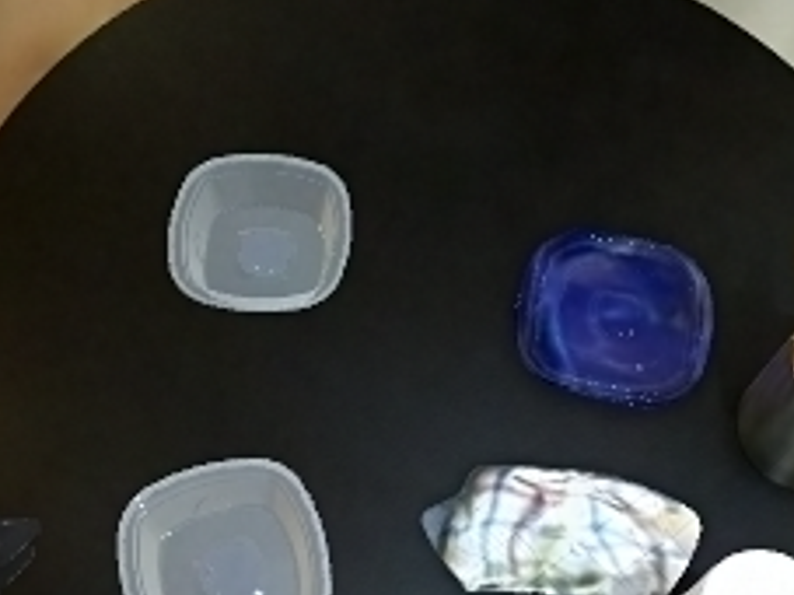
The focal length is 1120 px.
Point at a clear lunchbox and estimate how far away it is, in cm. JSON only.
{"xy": [201, 544], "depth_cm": 105.8}
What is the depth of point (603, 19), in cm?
131.5
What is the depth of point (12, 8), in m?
2.228
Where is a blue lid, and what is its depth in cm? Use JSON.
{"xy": [620, 341], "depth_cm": 114.2}
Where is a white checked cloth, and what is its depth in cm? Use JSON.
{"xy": [568, 516], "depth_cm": 106.0}
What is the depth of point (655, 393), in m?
1.111
